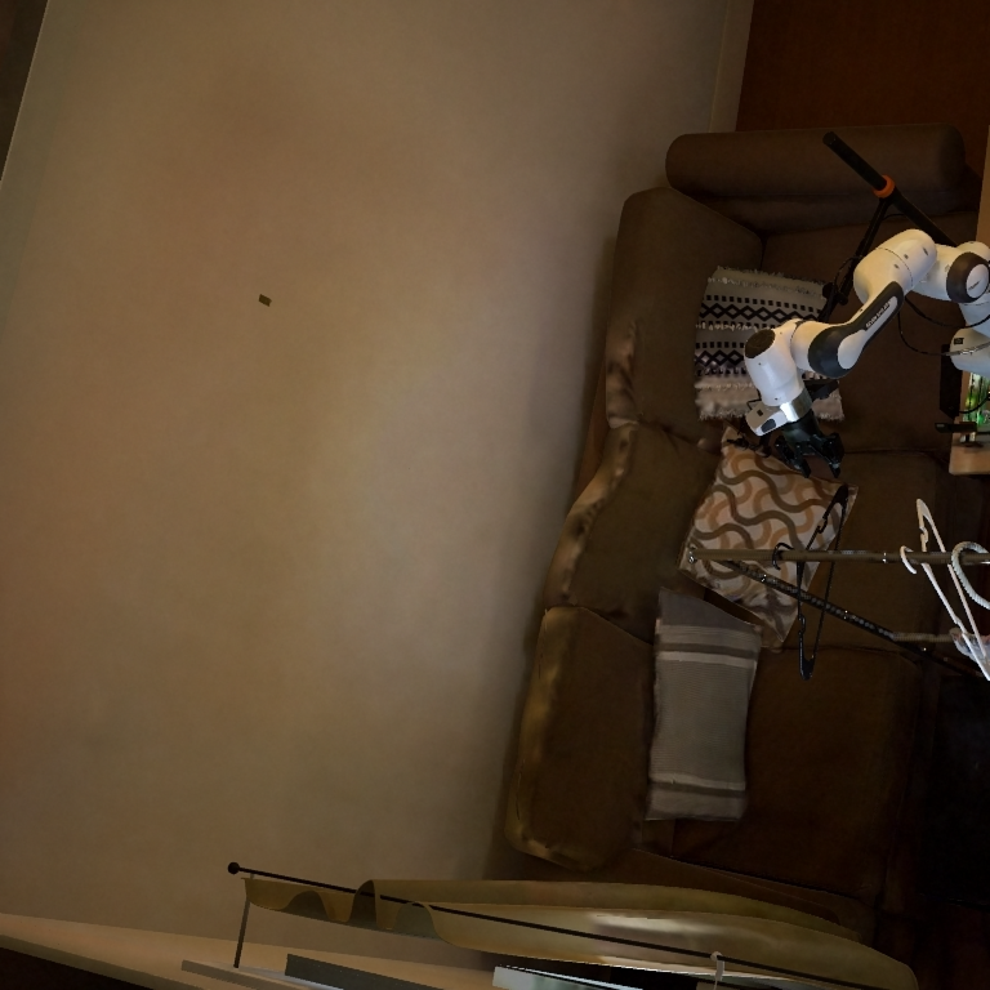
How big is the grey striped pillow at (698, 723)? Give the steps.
Actual span ~ 58.7 cm
Edge pixels: (688, 819), (712, 604)
Span in pixels = sqrt((712 - 688)**2 + (819 - 604)**2) = 216 px
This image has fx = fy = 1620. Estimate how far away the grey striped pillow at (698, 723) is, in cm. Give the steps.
Depth = focal length * actual span / span in pixels = 1620 * 58.7 / 216 = 440.2 cm
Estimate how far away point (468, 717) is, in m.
4.624
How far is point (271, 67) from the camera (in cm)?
414.7
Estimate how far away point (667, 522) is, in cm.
454.8
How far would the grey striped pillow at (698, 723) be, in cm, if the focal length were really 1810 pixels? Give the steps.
Depth = focal length * actual span / span in pixels = 1810 * 58.7 / 216 = 491.9 cm
